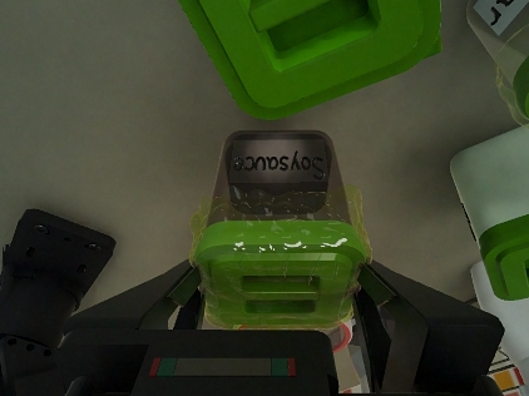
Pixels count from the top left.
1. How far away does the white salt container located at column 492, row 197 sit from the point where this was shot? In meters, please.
0.216 m
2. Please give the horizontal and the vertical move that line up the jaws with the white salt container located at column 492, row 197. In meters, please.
Right by 0.123 m, up by 0.013 m
